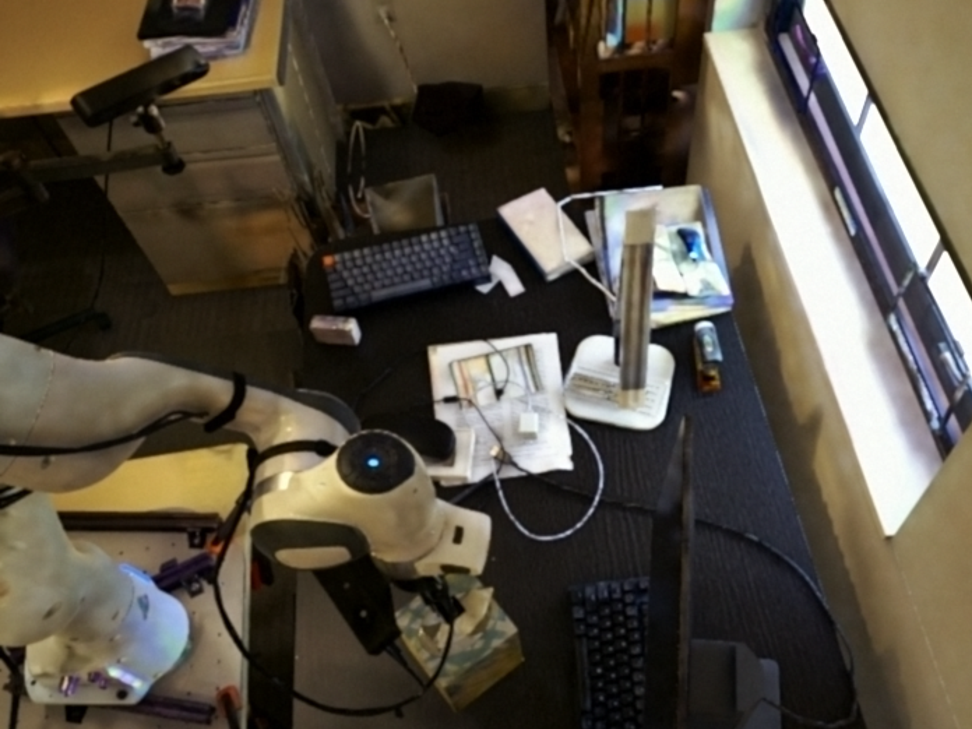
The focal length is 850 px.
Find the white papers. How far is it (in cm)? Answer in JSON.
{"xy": [542, 453], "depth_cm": 142.1}
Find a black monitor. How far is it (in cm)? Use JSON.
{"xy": [707, 711], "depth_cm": 93.4}
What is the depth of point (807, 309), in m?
1.493
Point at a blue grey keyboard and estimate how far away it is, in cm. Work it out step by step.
Position in the image: (458, 271)
Endpoints: (328, 289), (484, 252)
Apparent span = √((484 − 328)² + (289 − 252)²) = 160 px
Actual span ≈ 30.2 cm
Distance from the camera = focal length × actual span / apparent span = 850 × 30.2 / 160 = 160.4 cm
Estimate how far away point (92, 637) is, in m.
1.058
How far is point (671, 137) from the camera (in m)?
2.251
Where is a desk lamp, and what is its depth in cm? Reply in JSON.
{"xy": [638, 271], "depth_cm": 119.1}
